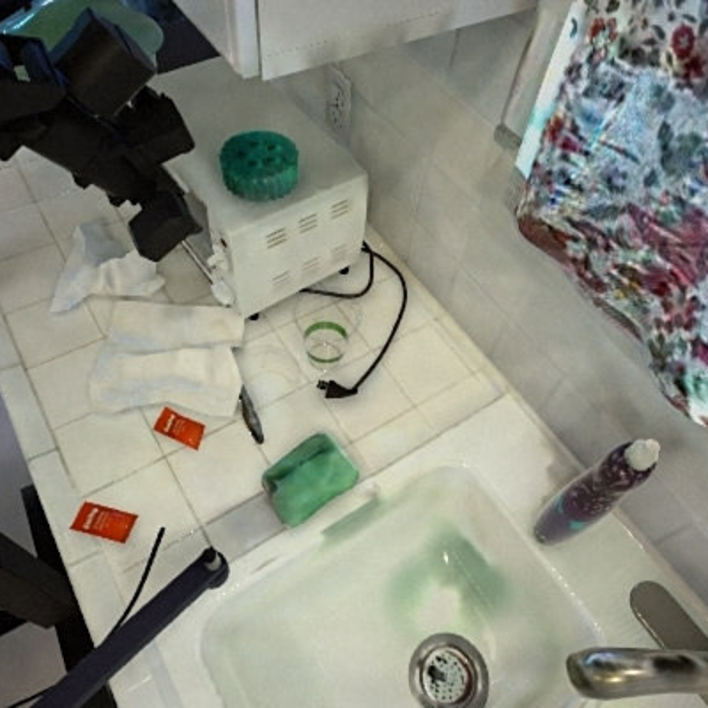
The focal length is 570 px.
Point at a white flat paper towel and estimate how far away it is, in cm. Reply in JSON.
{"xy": [207, 379], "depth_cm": 81.4}
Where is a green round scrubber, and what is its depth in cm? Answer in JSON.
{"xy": [248, 153], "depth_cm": 74.4}
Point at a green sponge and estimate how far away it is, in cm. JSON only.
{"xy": [291, 485], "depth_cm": 73.4}
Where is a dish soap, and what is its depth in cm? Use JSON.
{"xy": [631, 464], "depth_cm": 57.4}
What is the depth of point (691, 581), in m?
0.708
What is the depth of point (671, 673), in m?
0.478
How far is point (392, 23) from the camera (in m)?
0.461
